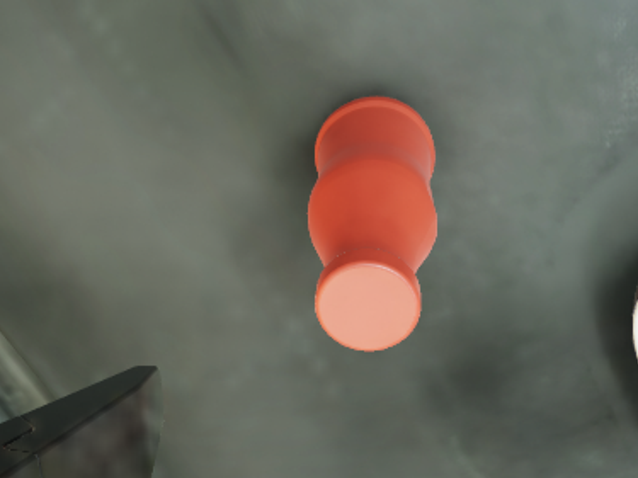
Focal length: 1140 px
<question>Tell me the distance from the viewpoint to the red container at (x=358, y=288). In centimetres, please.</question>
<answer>I'd say 22.2 cm.</answer>
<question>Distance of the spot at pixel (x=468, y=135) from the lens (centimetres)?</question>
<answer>Looks like 28.7 cm.</answer>
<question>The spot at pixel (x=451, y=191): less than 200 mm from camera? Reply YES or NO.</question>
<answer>NO</answer>
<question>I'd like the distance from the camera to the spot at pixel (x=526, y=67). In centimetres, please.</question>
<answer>Approximately 27.7 cm.</answer>
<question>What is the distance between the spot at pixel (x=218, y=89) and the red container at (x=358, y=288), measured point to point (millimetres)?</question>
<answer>roughly 83 mm</answer>
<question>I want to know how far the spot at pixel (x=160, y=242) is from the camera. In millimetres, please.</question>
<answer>That's 306 mm.</answer>
